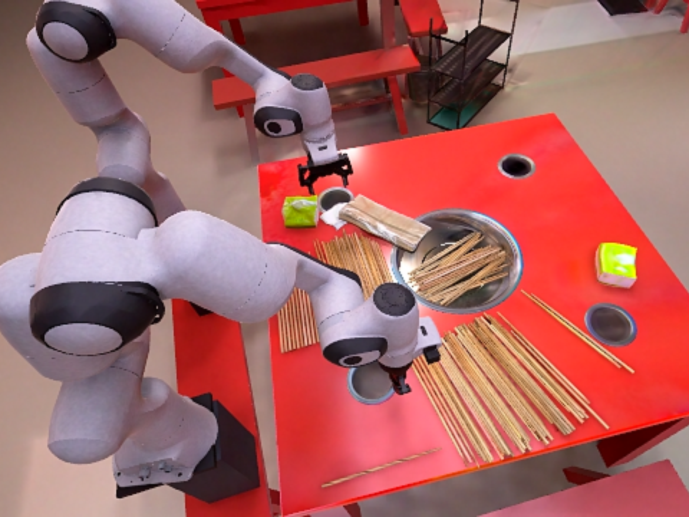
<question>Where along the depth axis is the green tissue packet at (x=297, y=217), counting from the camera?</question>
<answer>1.37 m</answer>
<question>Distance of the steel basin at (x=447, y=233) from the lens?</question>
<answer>1.39 m</answer>
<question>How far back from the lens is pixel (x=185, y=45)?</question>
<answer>0.90 m</answer>
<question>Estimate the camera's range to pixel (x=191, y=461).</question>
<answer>0.98 m</answer>
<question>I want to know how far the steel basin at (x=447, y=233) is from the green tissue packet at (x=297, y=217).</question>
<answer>0.46 m</answer>
